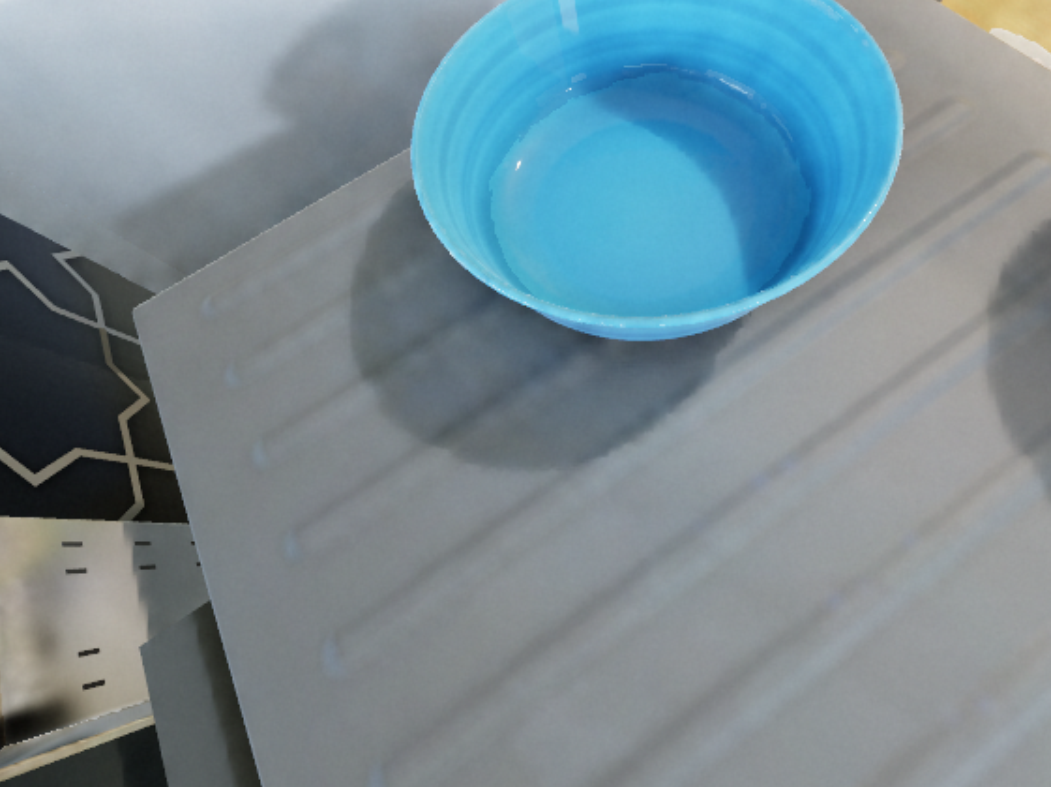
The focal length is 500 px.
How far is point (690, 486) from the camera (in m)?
0.13
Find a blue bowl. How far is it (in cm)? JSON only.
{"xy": [649, 214], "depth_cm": 15.5}
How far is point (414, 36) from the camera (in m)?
0.24
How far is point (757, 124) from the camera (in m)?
0.16
